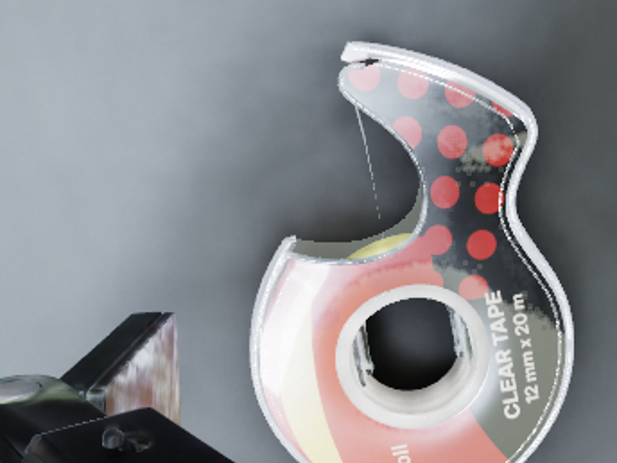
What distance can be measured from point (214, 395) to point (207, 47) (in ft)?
0.247

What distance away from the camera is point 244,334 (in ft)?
0.615

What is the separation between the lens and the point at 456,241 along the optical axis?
16.2 centimetres

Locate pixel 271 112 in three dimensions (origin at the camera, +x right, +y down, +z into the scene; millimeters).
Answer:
(-7, -25, 179)

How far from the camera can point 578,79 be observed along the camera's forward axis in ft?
0.568

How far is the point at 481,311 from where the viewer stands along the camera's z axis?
16.4 centimetres

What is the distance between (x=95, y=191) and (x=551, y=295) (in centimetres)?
9.7

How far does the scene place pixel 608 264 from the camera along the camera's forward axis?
179 mm

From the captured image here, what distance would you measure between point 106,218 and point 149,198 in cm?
1.0

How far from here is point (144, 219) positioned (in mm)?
185

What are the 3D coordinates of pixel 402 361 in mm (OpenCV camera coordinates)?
(21, 29, 186)

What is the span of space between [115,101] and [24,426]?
0.107 meters

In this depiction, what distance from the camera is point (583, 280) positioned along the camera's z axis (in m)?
0.180

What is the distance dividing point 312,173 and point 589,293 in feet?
0.214

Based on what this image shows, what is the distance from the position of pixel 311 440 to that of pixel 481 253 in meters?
0.051

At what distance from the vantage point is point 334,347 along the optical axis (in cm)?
16.8

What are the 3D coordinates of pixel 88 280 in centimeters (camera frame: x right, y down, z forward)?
(-4.7, 1.1, 18.8)

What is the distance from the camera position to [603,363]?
18.3 centimetres
